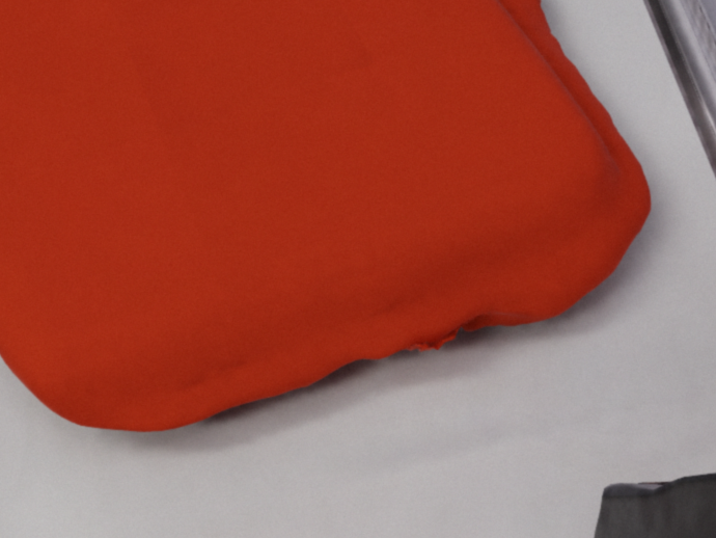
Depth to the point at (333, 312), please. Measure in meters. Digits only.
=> 0.317
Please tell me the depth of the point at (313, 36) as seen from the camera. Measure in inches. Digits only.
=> 14.6
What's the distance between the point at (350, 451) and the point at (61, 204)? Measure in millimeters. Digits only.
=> 126
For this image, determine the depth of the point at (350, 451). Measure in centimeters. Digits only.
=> 33.9
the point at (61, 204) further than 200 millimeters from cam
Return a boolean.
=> true
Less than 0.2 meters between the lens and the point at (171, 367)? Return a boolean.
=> false
